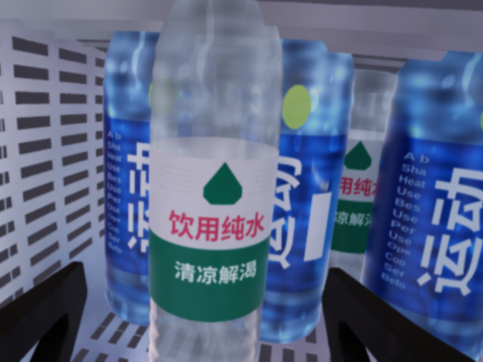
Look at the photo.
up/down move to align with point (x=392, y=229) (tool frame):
Down 3.8 cm
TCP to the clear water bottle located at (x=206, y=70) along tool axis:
5.8 cm
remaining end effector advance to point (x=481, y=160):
7.0 cm
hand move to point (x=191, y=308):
Left 0.7 cm; down 5.0 cm; forward 3.2 cm
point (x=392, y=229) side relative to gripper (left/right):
Right
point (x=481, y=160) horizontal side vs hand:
Right
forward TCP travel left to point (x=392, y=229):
7.9 cm
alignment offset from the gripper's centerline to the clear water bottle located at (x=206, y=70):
Left 0.1 cm; up 5.1 cm
